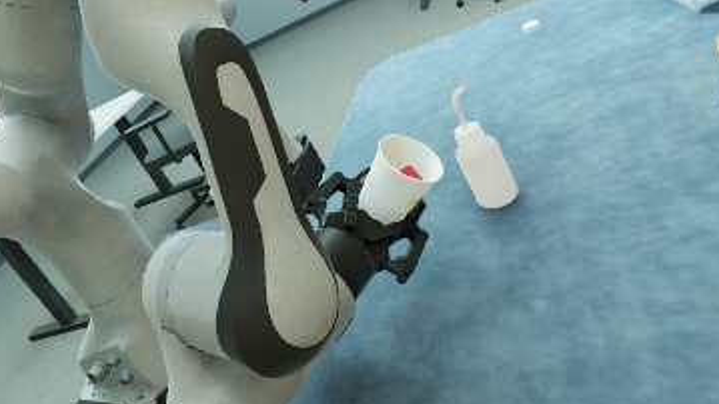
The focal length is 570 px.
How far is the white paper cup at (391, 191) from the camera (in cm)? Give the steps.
Actual size ≈ 9.9 cm
Edge pixels: (376, 219), (420, 142)
Size in pixels = √((420 - 376)² + (219 - 142)²) = 89 px
Distance from the camera = focal length × actual size / size in pixels = 570 × 9.9 / 89 = 63.4 cm
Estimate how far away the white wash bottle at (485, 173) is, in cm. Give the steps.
Actual size ≈ 5.0 cm
Edge pixels: (468, 181), (506, 165)
Size in pixels = √((506 - 468)² + (181 - 165)²) = 41 px
Distance from the camera = focal length × actual size / size in pixels = 570 × 5.0 / 41 = 69.5 cm
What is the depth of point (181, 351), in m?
0.45
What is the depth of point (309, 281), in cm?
39.3
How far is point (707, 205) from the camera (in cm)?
56.1
